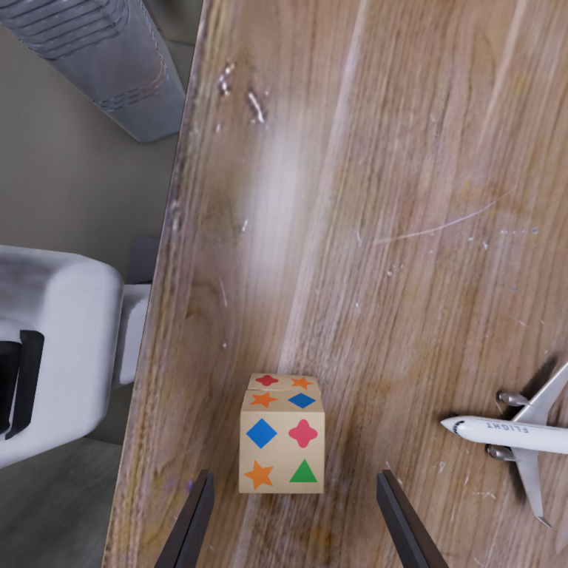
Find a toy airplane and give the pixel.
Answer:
[526, 440]

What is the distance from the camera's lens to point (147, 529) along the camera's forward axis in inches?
7.71

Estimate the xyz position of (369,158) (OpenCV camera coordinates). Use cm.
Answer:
(6.2, -9.1, 17.4)

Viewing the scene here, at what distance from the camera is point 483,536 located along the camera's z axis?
19.6 cm

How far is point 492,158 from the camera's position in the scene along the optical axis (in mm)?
174

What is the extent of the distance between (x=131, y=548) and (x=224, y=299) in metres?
0.222

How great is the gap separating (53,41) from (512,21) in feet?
2.934

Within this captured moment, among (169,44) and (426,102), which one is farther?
(169,44)

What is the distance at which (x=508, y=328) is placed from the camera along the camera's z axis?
0.184m

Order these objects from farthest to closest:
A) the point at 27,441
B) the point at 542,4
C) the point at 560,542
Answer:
the point at 27,441, the point at 560,542, the point at 542,4

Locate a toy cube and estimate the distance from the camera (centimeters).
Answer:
[293,419], 13.6 centimeters

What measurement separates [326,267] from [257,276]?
2.05 inches

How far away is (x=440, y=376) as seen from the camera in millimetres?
186

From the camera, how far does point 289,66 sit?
170mm

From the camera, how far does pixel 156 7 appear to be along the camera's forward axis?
2.800ft

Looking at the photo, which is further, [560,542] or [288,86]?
[560,542]

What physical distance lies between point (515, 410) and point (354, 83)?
27.6 cm

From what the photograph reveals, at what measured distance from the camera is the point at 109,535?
0.196 m

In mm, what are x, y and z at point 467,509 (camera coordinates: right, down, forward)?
(149, 183, 195)
